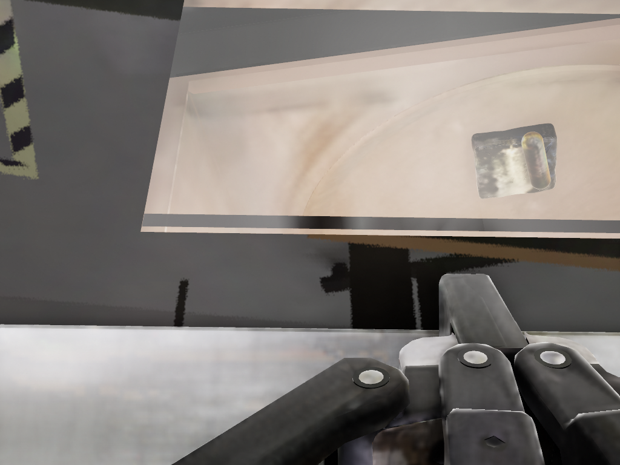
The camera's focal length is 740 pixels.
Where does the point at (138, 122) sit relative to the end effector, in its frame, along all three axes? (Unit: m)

left: 0.088 / up: 0.031 / forward: 0.065

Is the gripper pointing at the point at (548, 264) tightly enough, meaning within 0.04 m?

Yes

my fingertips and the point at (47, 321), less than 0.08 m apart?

No

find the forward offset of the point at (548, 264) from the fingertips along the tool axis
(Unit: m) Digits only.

0.024

